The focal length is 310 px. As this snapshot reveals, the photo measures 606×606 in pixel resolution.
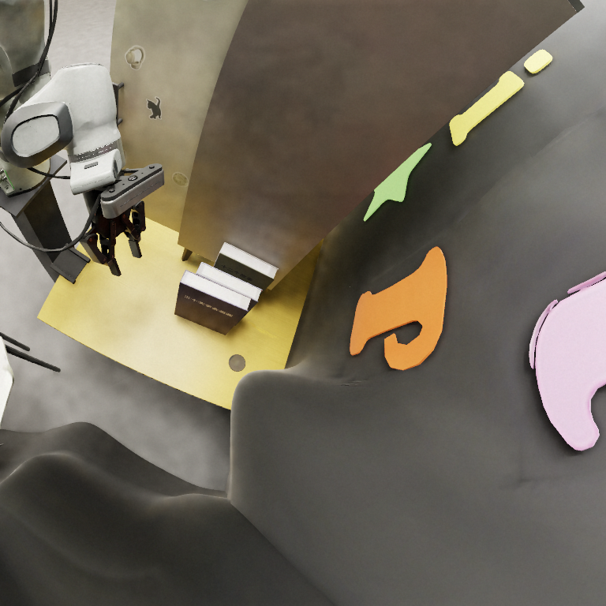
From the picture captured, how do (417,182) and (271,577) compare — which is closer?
(271,577)

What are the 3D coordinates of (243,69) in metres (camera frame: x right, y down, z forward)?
(-0.085, -0.333, 0.345)

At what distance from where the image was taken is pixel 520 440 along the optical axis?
0.868ft

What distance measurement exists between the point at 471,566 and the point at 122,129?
0.902 meters

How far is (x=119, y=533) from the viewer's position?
438 millimetres

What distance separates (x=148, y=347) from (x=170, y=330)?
0.084 meters

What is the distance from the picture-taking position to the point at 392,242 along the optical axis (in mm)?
677

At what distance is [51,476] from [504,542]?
786 mm

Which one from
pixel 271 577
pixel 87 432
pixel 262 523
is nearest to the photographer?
pixel 271 577

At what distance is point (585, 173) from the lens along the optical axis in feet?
0.755

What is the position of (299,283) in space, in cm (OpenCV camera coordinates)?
(-1.3, -6.9, 110.2)

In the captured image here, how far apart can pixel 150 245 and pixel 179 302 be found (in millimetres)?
281

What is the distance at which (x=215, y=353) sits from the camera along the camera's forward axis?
2.929ft

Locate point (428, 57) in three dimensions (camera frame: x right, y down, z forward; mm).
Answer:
(152, -298, 267)

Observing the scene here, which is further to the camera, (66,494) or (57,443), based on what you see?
(57,443)

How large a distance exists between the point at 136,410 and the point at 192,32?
1547 millimetres

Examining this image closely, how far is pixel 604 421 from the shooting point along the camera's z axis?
0.578 ft

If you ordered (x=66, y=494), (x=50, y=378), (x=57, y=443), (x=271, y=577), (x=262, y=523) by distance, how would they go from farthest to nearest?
(x=50, y=378)
(x=57, y=443)
(x=66, y=494)
(x=262, y=523)
(x=271, y=577)

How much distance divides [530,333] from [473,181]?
0.307 meters

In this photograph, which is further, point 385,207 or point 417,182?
point 385,207

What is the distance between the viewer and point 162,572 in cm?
35.6

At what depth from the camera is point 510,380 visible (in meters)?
0.299

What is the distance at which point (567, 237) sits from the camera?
0.821 ft
